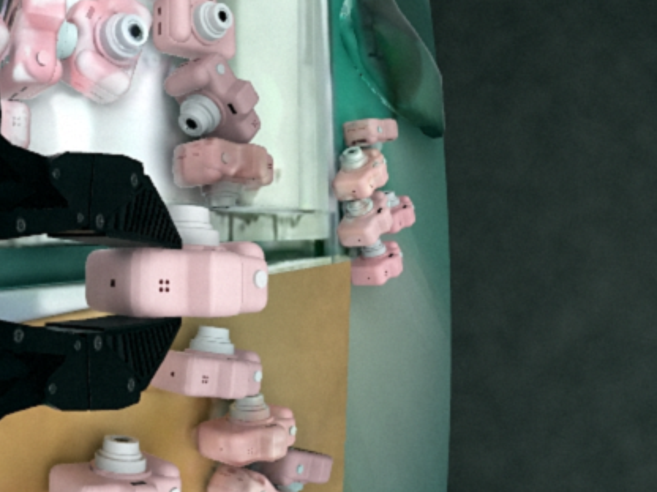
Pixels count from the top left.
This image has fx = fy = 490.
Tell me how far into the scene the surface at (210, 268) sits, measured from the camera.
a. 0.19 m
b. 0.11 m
a. 0.19 m
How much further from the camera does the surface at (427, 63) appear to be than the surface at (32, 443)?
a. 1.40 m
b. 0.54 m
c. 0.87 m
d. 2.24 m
b. 0.54 m
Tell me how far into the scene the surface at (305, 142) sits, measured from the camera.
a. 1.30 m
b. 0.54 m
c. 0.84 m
b. 0.54 m
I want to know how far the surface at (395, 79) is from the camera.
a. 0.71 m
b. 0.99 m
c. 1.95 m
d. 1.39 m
a. 0.71 m
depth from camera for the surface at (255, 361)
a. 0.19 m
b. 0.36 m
b. 0.36 m
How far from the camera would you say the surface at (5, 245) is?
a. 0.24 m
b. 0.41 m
a. 0.24 m
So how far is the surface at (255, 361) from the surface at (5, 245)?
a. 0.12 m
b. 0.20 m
b. 0.20 m
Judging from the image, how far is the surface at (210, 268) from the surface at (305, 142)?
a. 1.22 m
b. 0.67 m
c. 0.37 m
c. 0.37 m
